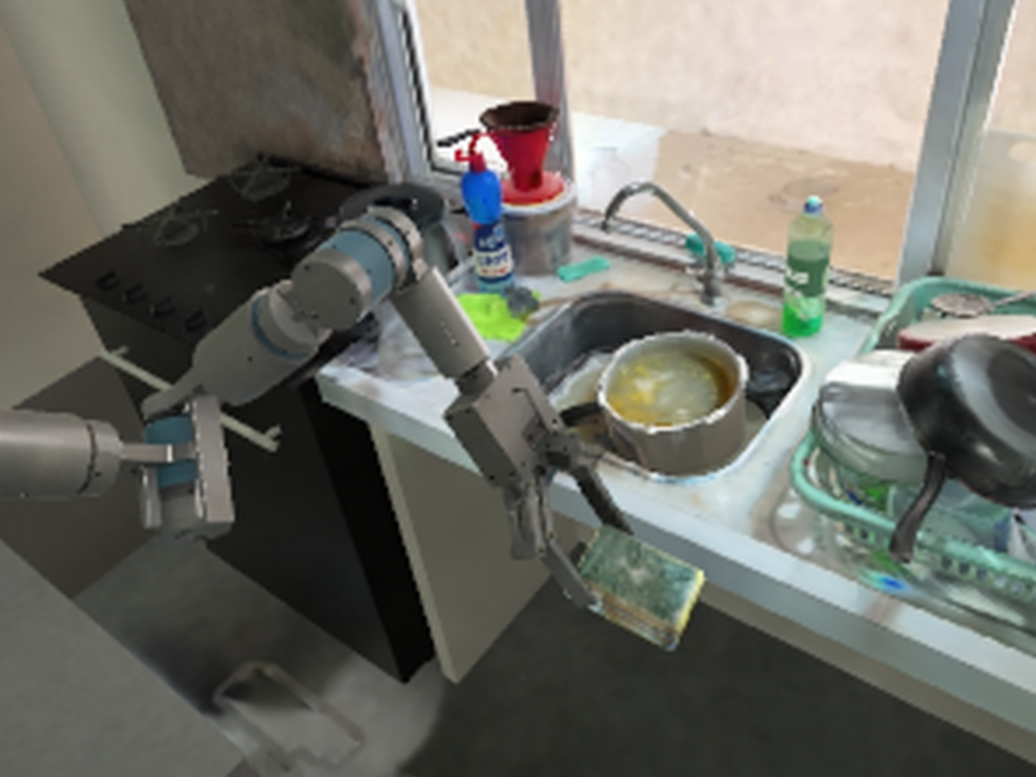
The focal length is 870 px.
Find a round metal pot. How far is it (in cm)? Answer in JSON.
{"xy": [663, 411], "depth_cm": 128.7}
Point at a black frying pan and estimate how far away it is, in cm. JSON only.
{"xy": [1006, 414], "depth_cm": 89.7}
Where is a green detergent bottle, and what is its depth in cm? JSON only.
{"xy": [810, 281], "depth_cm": 125.6}
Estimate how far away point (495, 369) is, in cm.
73.6
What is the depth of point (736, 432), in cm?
126.9
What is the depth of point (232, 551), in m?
2.153
